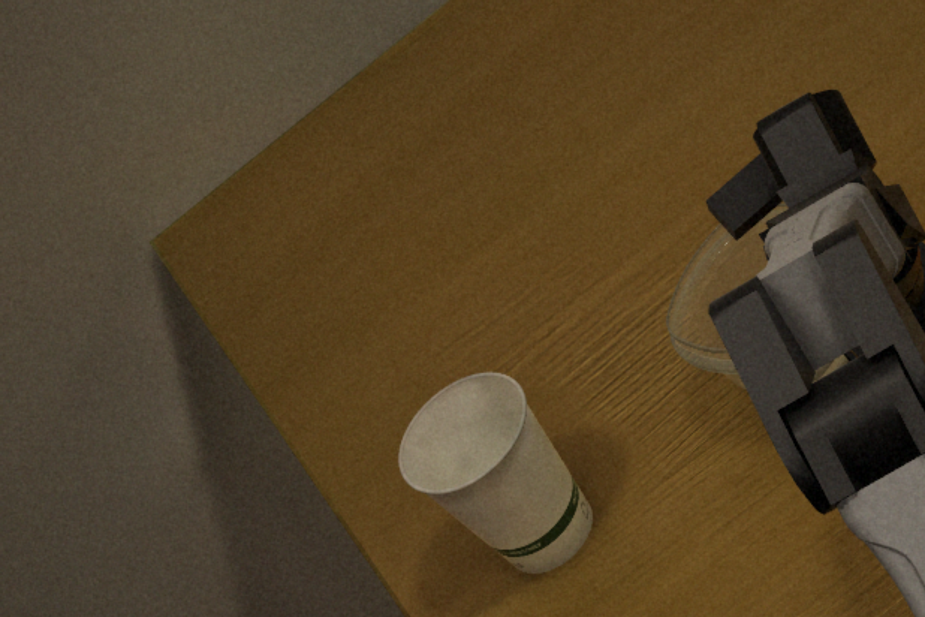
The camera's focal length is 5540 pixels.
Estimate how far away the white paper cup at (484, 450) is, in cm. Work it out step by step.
Real size ≈ 12.8 cm
Opposite edges: (425, 404), (589, 531)
Size in pixels = √((589 - 425)² + (531 - 404)²) = 207 px
Depth = focal length × real size / size in pixels = 5540 × 12.8 / 207 = 342.6 cm
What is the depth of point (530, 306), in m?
3.579
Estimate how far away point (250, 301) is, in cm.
372.6
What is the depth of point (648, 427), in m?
3.451
